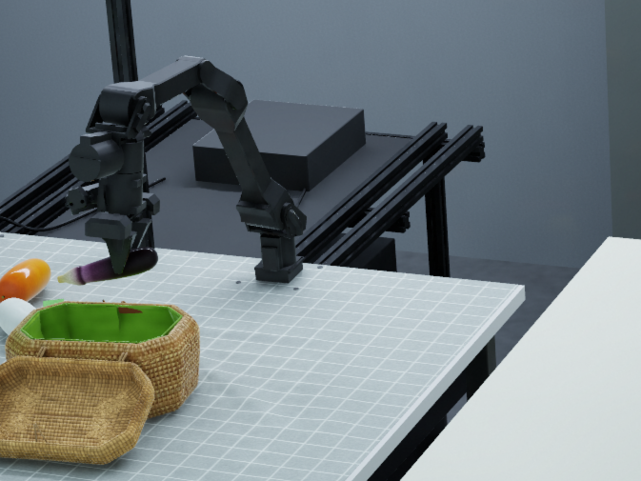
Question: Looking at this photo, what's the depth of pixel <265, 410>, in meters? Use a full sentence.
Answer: From the viewpoint of this photo, pixel <265, 410> is 4.3 metres away.

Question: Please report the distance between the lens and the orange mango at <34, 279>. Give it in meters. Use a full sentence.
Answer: Measured from the camera, the orange mango at <34, 279> is 4.7 metres away.

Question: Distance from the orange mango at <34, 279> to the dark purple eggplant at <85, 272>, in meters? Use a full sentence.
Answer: The actual distance between the dark purple eggplant at <85, 272> and the orange mango at <34, 279> is close to 0.3 metres.

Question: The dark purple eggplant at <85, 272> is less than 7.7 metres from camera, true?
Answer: yes

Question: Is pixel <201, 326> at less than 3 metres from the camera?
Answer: no

